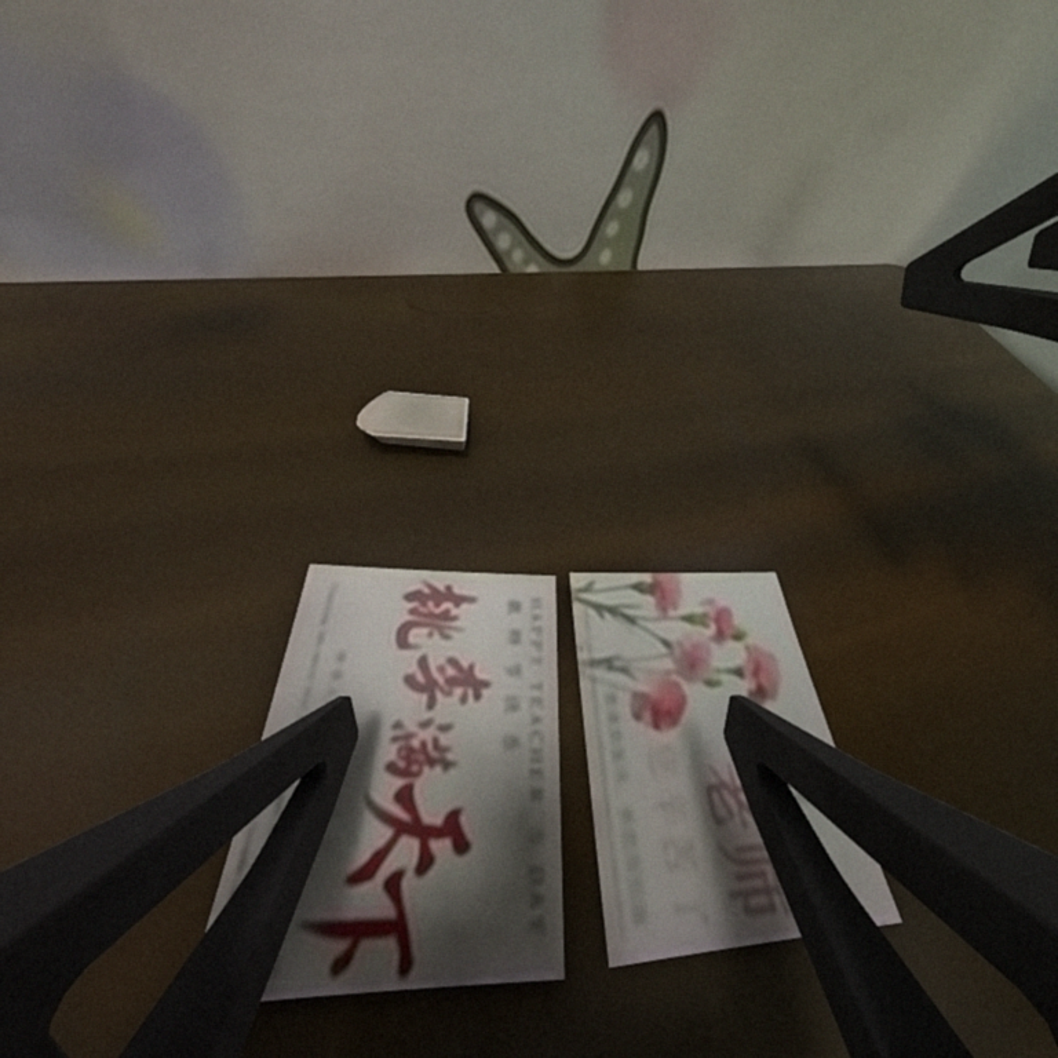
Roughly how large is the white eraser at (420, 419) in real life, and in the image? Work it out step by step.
Actual span ≈ 4.6 cm
Edge pixels: (359, 414), (466, 424)
Span in pixels = √((466 - 359)² + (424 - 414)²) = 107 px
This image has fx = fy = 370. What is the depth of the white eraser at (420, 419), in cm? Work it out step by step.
Depth = focal length · actual span / span in pixels = 370 · 4.6 / 107 = 15.9 cm
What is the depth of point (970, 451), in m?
0.218
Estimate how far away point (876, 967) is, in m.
0.063
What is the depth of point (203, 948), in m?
0.067
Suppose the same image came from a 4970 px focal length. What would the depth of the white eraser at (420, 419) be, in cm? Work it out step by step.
Depth = focal length · actual span / span in pixels = 4970 · 4.6 / 107 = 213.7 cm
